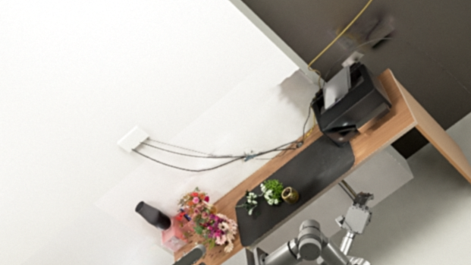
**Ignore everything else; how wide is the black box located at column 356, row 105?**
0.4 metres

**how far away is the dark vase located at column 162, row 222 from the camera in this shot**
4.5 metres

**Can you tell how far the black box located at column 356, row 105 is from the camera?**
3.9 metres

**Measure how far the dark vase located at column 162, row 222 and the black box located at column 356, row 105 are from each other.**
1.4 metres

